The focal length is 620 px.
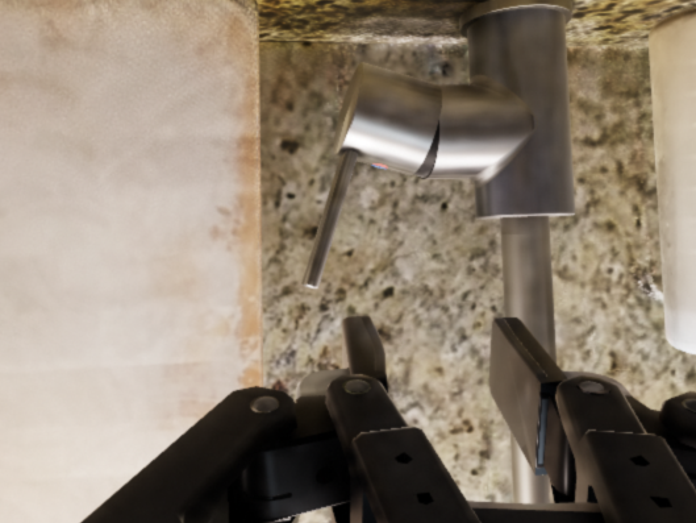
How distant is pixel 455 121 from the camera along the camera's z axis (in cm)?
28.5

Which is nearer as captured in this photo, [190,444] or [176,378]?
[190,444]

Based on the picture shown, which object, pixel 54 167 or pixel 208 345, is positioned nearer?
pixel 54 167

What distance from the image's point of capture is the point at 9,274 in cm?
24.9

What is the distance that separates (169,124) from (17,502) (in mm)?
181

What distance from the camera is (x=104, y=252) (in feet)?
0.840

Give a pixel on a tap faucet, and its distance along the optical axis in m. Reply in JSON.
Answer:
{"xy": [530, 161], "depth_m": 0.294}

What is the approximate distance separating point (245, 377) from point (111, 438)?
65 millimetres

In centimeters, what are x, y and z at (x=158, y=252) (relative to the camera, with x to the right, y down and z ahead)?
(-8.2, -0.4, 26.1)

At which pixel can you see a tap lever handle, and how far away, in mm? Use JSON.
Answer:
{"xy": [391, 129], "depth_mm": 281}

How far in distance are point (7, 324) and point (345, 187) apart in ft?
0.525

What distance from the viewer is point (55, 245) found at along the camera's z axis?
25.1 cm

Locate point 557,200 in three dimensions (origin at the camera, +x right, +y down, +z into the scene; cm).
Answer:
(9.7, -2.9, 29.6)

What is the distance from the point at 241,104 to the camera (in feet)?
0.840

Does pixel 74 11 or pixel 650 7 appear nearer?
pixel 74 11

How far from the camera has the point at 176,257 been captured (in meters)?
0.264

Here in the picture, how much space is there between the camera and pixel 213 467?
98 mm

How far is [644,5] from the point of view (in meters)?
0.315

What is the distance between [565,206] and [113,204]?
0.206 meters
